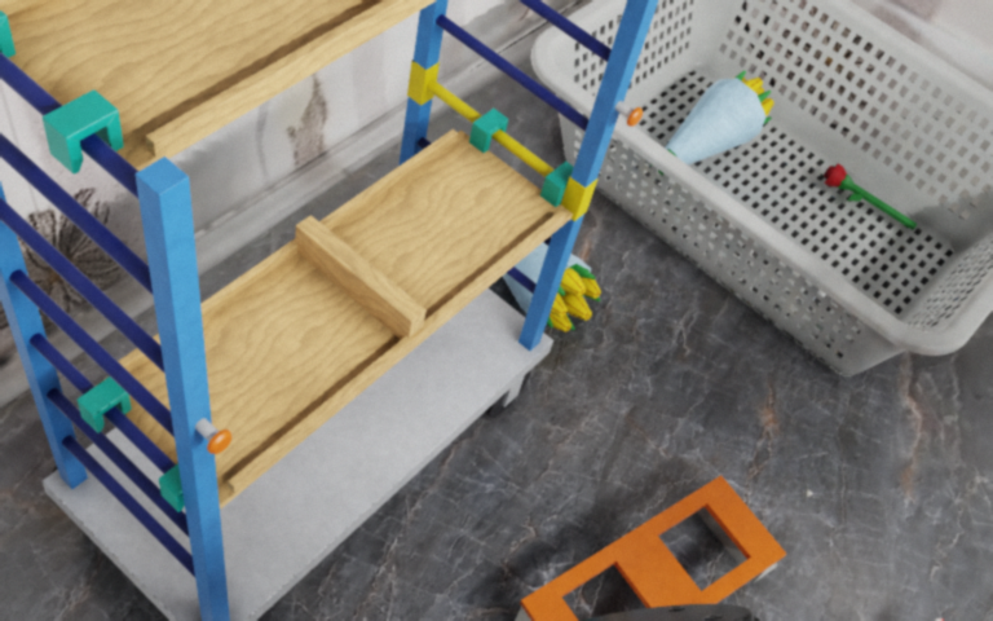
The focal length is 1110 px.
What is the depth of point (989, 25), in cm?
86.5
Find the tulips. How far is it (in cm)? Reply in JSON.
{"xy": [736, 101], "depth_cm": 86.8}
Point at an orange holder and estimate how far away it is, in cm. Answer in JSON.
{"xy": [759, 555], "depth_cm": 65.4}
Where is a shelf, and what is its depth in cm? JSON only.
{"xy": [360, 318], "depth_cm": 52.5}
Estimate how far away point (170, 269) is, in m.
0.317
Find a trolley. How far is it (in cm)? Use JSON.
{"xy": [201, 571], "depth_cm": 49.9}
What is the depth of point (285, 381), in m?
0.498
